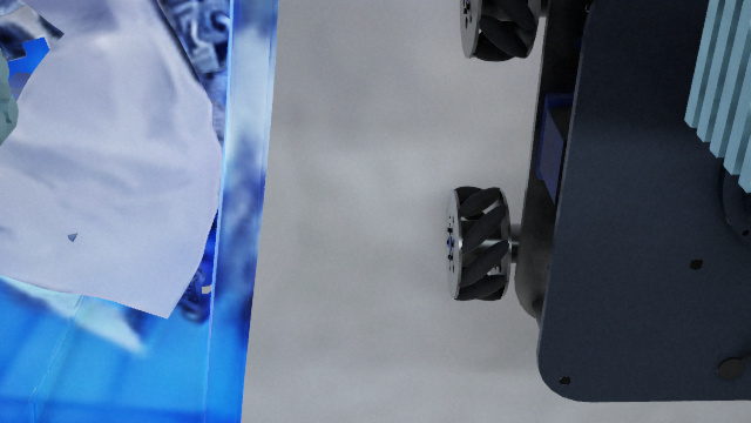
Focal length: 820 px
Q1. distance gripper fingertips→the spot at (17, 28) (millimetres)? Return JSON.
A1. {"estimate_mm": 324}

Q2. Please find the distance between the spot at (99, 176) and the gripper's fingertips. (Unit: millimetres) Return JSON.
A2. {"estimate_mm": 340}

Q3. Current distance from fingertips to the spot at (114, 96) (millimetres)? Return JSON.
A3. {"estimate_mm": 312}

